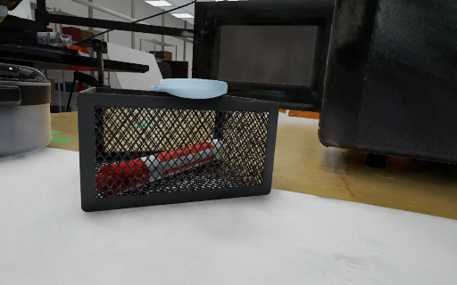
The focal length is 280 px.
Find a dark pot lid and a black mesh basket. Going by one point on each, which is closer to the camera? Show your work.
Dark pot lid: at (30, 75), depth: about 22.9 cm
Black mesh basket: at (94, 103), depth: about 13.1 cm
Comparison: 13.1 < 22.9
Closer: black mesh basket
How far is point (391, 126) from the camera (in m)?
0.229
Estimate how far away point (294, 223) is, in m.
0.144
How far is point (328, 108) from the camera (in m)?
0.242
